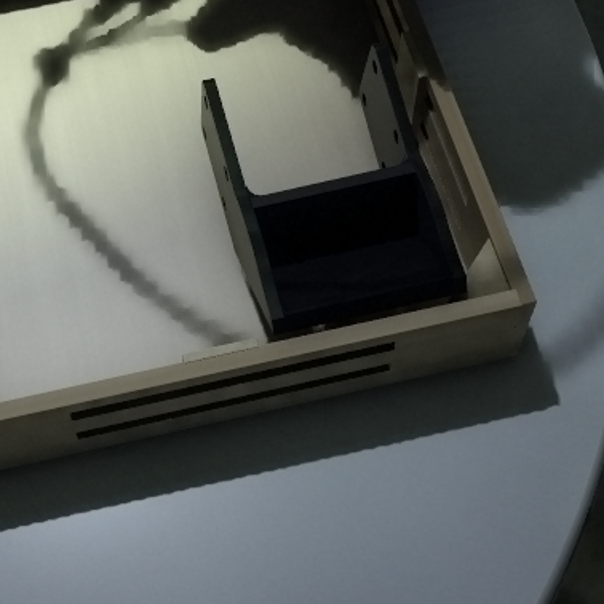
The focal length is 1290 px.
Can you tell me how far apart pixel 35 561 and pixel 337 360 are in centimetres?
16.2

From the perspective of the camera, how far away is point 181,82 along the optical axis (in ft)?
2.294

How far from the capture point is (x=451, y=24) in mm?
724

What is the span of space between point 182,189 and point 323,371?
0.458 ft

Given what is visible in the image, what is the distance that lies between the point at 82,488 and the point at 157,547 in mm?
45

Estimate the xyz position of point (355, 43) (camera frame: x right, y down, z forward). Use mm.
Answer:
(29, -141, 714)

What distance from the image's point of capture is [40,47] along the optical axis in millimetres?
709

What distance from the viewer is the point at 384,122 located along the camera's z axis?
63.5 cm

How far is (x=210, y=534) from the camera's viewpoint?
0.576 meters

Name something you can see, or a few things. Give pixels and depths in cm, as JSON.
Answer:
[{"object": "black bracket", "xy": [374, 232], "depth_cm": 62.5}]

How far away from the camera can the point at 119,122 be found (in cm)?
68.5

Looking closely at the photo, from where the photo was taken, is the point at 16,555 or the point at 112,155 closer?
the point at 16,555

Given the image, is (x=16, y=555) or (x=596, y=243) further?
(x=596, y=243)

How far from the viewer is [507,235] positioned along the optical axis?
1.959 ft

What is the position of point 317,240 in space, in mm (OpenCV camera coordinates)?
(7, -30, 625)

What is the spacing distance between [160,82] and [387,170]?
0.164m

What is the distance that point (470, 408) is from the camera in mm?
610

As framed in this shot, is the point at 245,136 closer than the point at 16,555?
No
